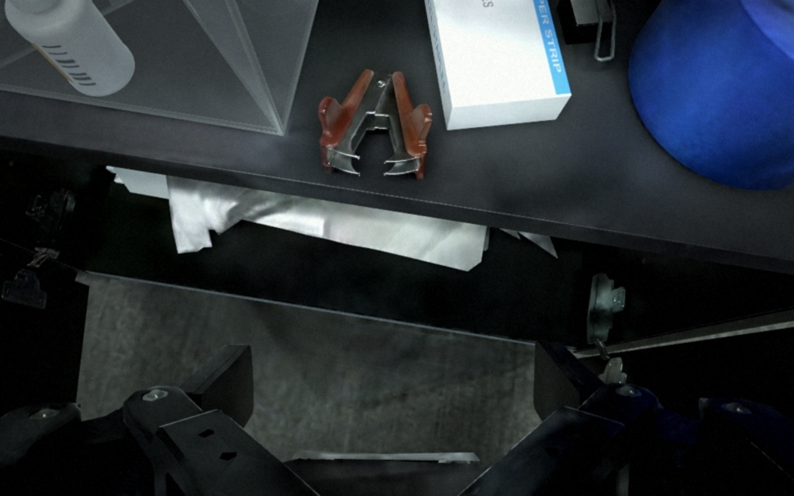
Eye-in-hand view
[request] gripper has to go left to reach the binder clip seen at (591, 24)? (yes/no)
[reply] No.
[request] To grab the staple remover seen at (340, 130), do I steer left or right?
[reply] Left.
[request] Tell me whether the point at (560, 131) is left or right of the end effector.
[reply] Right.
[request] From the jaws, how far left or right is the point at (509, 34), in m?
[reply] 0.05 m to the right.
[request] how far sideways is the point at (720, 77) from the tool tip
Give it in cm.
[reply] 12 cm to the right.
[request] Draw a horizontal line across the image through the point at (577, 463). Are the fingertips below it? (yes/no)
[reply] No.
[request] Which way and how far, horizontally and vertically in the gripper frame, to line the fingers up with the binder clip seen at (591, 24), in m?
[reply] 0.09 m to the right, then 0.13 m up.
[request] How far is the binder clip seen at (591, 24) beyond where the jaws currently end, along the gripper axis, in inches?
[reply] About 4 in.
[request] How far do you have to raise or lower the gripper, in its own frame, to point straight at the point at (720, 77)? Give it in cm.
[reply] 10 cm up.
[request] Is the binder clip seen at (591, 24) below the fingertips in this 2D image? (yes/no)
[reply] No.
